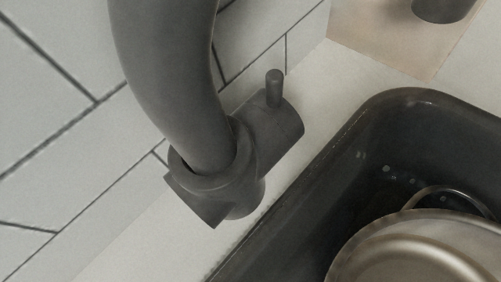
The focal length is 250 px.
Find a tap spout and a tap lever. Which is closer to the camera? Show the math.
Tap spout: at (167, 36), depth ~ 4.4 cm
Tap lever: at (268, 100), depth ~ 10.7 cm
Compare the depths: 4.4 < 10.7
Closer to the camera: tap spout
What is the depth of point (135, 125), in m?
0.102
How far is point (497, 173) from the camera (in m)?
0.139
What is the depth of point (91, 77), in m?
0.078
